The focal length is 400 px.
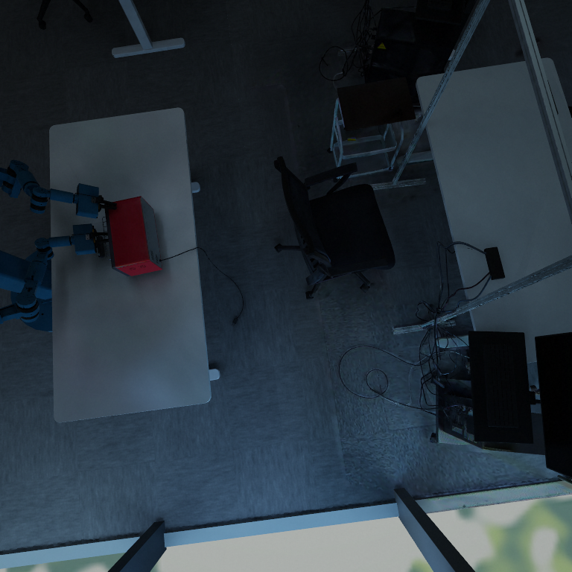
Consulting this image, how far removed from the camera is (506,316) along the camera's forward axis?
1.923 meters

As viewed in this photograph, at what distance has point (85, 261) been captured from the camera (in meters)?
2.062

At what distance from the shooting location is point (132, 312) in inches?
78.67

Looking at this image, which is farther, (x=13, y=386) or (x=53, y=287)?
(x=13, y=386)

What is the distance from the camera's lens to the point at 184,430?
257.0 cm

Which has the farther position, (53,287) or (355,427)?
(355,427)

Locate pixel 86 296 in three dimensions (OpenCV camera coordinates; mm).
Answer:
(-1020, 51, 2025)

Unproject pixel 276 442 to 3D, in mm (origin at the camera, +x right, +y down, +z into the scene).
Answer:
(-59, 1001, 2534)

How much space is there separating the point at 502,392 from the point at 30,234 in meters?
3.153

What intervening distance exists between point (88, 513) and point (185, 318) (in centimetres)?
155.4

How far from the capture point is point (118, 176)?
7.055 ft

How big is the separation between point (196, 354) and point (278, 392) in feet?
2.749

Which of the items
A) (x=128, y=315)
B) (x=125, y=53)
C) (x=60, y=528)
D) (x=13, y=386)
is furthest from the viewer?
(x=125, y=53)

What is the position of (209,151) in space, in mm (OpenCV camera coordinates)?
(-569, -1003, 2960)

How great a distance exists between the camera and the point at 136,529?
2464mm

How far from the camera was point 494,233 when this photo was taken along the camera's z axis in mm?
2008

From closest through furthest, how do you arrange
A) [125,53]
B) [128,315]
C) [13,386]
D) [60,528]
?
[128,315], [60,528], [13,386], [125,53]

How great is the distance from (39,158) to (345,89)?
2.334 m

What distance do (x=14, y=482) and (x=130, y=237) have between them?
192.6 centimetres

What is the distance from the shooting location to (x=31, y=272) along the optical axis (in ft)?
5.832

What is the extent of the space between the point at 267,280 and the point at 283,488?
133.8 centimetres

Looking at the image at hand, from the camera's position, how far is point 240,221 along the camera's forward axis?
2840 millimetres
